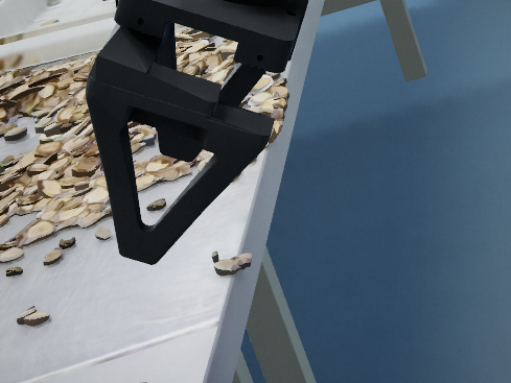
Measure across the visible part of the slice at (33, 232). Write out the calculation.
Physical span ~ 2.4 cm
Edge pixels: (16, 239), (56, 224)
Span in pixels = sqrt((56 - 16)**2 + (239 - 224)**2) = 43 px
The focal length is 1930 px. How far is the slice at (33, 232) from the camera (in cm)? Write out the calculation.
Depth = focal length * physical span / span in pixels = 1930 * 2.4 / 43 = 107.7 cm
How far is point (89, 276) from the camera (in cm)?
103.3
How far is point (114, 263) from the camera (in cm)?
103.8
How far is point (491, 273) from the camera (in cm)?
267.9
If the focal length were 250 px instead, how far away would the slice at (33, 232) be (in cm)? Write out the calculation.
Depth = focal length * physical span / span in pixels = 250 * 2.4 / 43 = 14.0 cm
